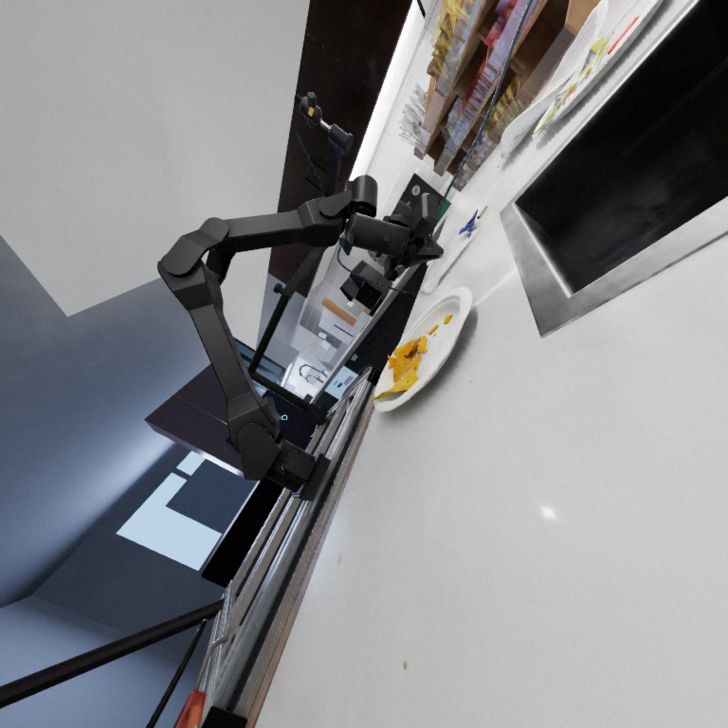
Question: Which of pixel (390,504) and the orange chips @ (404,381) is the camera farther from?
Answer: the orange chips @ (404,381)

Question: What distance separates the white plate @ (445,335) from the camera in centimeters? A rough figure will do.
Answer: 22 centimeters

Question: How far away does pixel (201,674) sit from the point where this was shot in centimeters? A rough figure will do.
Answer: 24 centimeters

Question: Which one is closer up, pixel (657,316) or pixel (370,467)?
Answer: pixel (657,316)

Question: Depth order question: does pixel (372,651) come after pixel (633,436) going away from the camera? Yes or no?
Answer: yes

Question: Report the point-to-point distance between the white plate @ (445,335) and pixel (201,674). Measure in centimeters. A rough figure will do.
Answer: 46 centimeters

